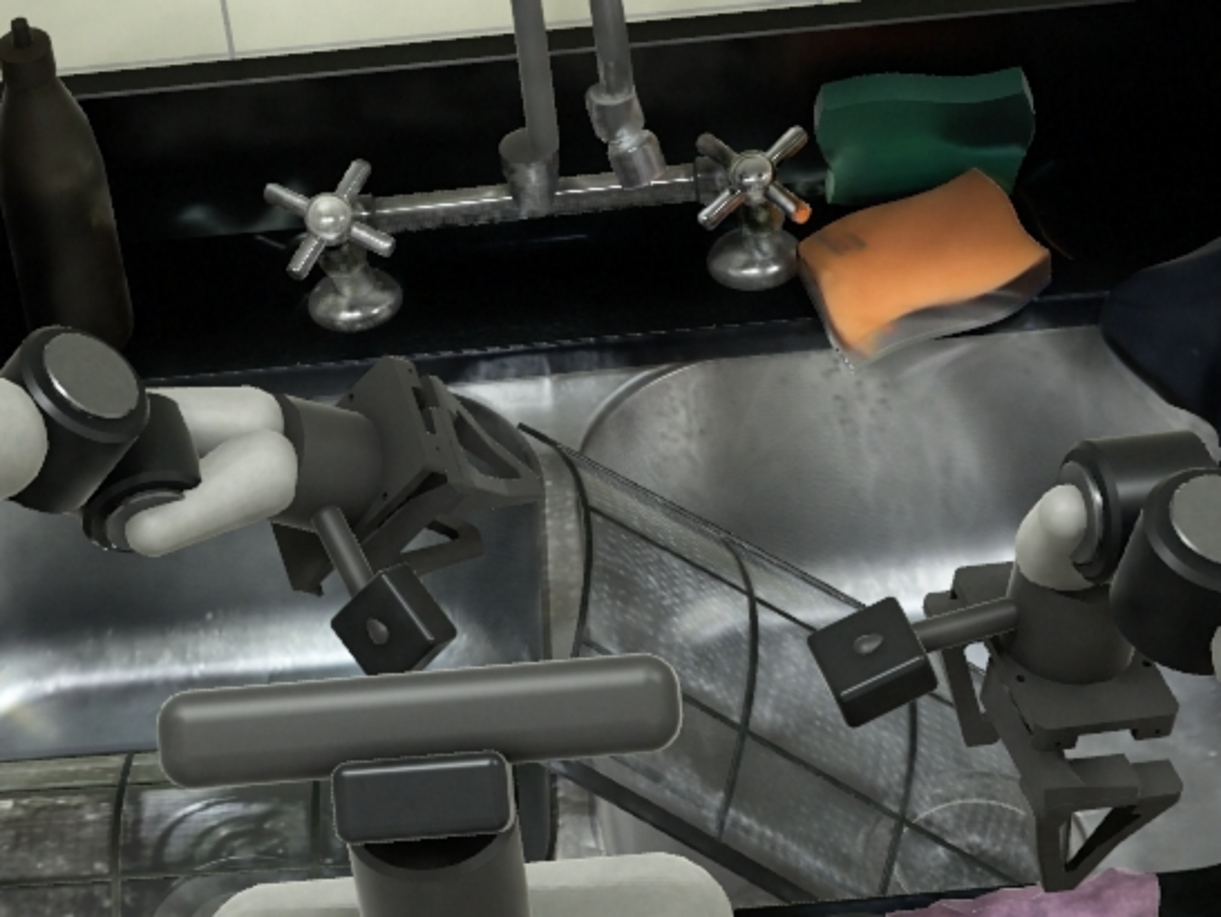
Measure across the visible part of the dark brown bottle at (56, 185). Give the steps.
Physical size ~ 5.3 cm
Edge pixels: (0, 197), (105, 176)
Size in the image = sqrt((105 - 0)**2 + (197 - 176)**2) = 107 px
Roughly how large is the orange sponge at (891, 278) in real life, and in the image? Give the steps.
Physical size ~ 11.4 cm
Edge pixels: (815, 308), (1023, 229)
Size in the image = sqrt((1023 - 815)**2 + (308 - 229)**2) = 222 px
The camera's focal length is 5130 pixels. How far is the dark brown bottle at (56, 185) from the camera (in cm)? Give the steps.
Depth = focal length * physical size / size in the image = 5130 * 5.3 / 107 = 254.1 cm
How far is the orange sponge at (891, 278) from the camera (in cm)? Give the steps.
Depth = focal length * physical size / size in the image = 5130 * 11.4 / 222 = 263.4 cm
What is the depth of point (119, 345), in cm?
260.3
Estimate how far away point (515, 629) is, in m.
2.661
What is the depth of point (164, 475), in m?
2.233
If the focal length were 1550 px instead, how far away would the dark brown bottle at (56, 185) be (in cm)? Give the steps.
Depth = focal length * physical size / size in the image = 1550 * 5.3 / 107 = 76.8 cm
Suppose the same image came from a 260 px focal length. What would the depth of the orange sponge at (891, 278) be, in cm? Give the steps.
Depth = focal length * physical size / size in the image = 260 * 11.4 / 222 = 13.4 cm
